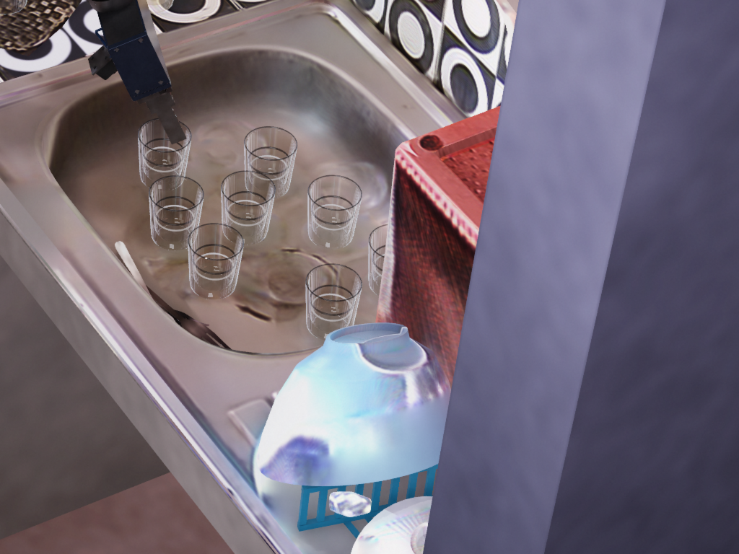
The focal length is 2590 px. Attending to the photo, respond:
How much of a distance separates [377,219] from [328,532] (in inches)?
20.84

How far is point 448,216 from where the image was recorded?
2.296m

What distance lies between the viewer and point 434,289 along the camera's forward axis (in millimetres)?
2369

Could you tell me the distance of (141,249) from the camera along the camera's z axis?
8.895ft

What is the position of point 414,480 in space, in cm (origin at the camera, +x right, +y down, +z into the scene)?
(4.1, 18.4, 234.7)

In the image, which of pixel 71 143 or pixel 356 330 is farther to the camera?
pixel 71 143

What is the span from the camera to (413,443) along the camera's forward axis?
7.567ft

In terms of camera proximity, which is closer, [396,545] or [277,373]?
[396,545]

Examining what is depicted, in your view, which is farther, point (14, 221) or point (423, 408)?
point (14, 221)

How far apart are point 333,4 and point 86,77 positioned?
31.1 centimetres

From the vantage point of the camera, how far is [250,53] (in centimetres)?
287.0

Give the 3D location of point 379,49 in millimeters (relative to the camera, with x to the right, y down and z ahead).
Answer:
(12, -253, 2881)

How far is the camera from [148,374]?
246.7cm

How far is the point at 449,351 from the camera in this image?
2385 mm

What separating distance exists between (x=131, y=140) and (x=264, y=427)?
0.567 meters

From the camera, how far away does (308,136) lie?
9.430ft

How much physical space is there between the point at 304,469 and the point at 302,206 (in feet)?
1.783
